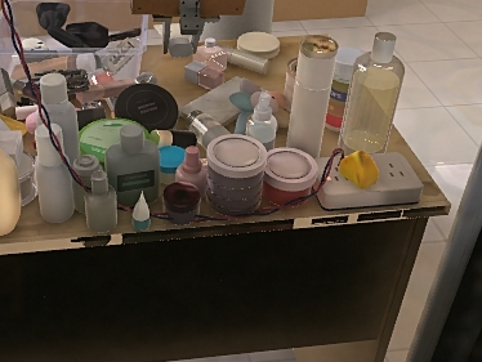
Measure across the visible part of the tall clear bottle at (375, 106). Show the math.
Real span: about 6.2 cm
Edge pixels: (346, 101), (395, 110)
Apparent span = sqrt((395 - 346)^2 + (110 - 101)^2) = 50 px
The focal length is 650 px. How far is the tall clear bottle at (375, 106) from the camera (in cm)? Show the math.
Depth = focal length * real span / apparent span = 650 * 6.2 / 50 = 80.6 cm
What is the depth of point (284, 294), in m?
0.911
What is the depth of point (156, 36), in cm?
268.3
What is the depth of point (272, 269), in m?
0.879
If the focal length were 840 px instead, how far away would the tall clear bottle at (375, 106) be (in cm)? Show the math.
Depth = focal length * real span / apparent span = 840 * 6.2 / 50 = 104.2 cm
